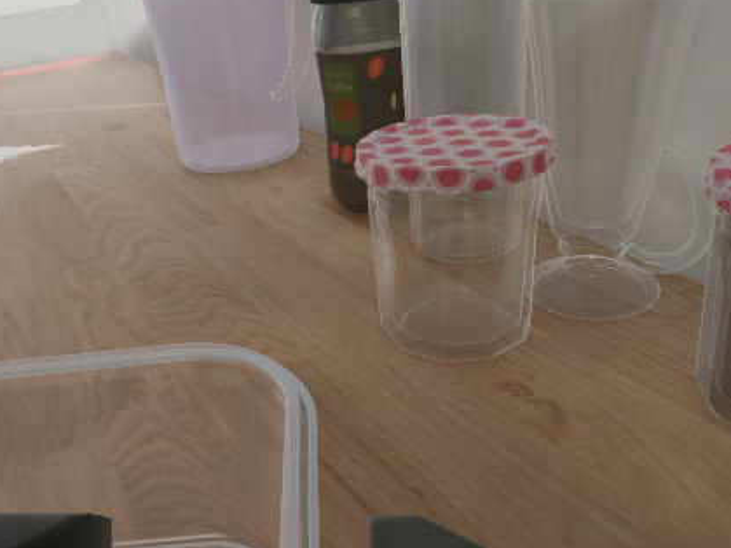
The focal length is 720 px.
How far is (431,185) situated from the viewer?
0.953ft

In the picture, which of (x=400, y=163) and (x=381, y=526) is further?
(x=400, y=163)

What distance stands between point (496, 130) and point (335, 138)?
17.9 centimetres

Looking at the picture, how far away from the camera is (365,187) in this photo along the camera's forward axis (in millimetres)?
497

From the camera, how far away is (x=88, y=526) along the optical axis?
0.273 feet

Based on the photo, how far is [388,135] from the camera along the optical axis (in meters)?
0.343

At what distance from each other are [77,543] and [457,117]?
1.001 ft

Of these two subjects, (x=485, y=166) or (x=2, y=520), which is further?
(x=485, y=166)

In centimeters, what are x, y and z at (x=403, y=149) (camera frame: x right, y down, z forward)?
(1.6, -5.5, 32.1)

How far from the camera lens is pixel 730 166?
264mm

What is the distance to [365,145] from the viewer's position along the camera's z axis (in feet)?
1.070

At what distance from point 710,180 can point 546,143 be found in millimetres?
64

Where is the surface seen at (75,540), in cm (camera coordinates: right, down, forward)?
(-3.3, 3.0, 7.9)

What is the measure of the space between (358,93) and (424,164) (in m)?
0.187

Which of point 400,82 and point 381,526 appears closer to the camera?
point 381,526

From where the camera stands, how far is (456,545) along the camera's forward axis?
84 mm

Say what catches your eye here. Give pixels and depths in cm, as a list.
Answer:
- glass jar [435, 278]: 31.4 cm
- tall clear glass [608, 126]: 32.3 cm

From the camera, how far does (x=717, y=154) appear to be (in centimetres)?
27.6
